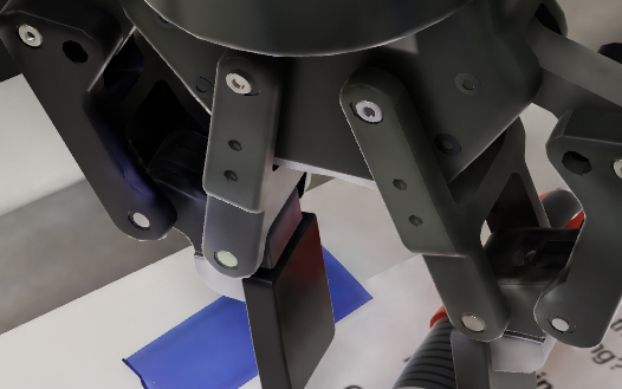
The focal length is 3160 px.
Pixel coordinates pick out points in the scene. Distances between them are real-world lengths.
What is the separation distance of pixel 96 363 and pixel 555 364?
0.099 meters

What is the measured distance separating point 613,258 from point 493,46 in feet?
0.158

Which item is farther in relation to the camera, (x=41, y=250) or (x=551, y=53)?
(x=41, y=250)

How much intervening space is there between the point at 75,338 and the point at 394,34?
0.175m

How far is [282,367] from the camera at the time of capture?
647 millimetres

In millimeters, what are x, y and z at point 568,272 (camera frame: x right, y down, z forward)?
(47, 14, 583)

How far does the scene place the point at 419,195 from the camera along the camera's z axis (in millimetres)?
579

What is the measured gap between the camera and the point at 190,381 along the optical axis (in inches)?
26.71

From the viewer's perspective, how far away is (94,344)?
0.687 metres

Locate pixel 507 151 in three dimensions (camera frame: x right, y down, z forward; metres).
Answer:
(0.037, -0.008, 0.601)

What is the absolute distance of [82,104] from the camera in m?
0.610

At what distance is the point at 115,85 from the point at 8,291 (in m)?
0.101

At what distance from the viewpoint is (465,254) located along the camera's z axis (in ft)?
1.937

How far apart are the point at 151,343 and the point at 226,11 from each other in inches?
6.52

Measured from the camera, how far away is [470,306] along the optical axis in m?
0.602

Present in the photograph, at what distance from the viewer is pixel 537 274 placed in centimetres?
59.9

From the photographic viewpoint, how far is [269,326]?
0.639 m

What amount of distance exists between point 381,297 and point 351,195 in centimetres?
3.7

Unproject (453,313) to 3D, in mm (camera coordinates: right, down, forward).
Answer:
(27, 23, 606)
